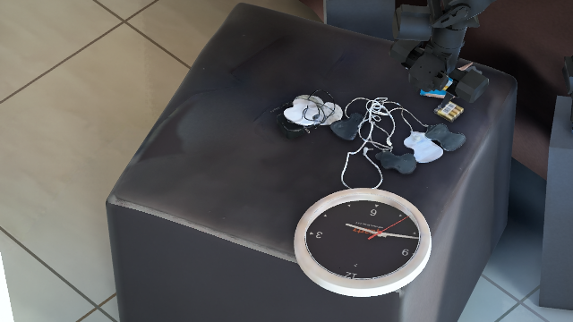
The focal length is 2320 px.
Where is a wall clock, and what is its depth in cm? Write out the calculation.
Pixel: (381, 227)
Endpoints: (293, 242), (431, 242)
Size in pixels = 431 - 293 = 138 px
Actual size: about 24.8 cm
Distance from the camera = focal length * actual size / size in pixels = 2320 * 24.8 / 138 = 416.9 cm
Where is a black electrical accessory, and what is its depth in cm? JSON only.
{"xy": [288, 131], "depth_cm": 440.8}
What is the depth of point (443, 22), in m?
4.138
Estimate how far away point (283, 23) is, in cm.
465.1
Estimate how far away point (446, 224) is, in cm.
435.3
